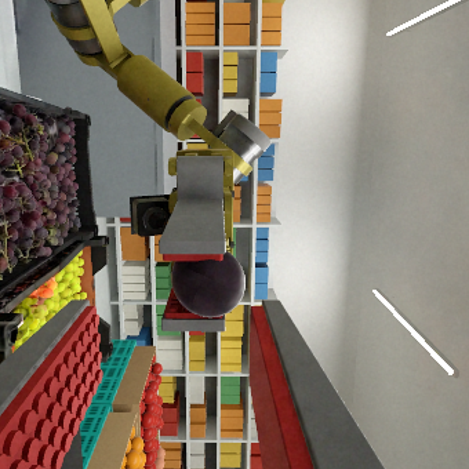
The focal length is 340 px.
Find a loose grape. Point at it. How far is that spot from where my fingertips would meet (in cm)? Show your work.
Where the fingertips would meet: pixel (174, 347), depth ≈ 8.6 cm
Loose grape: pixel (208, 290), depth ≈ 11.5 cm
Forward = object depth - fingertip depth = 11.5 - 8.6 = 2.9 cm
Right of the fingertips ≈ 0.8 cm
Down from the fingertips ≈ -0.7 cm
Total distance = sqrt(forward^2 + right^2 + down^2) = sqrt(2.9^2 + 0.8^2 + (-0.7)^2) = 3.1 cm
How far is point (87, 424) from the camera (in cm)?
149.9
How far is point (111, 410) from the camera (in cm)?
162.9
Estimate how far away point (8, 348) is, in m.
0.519
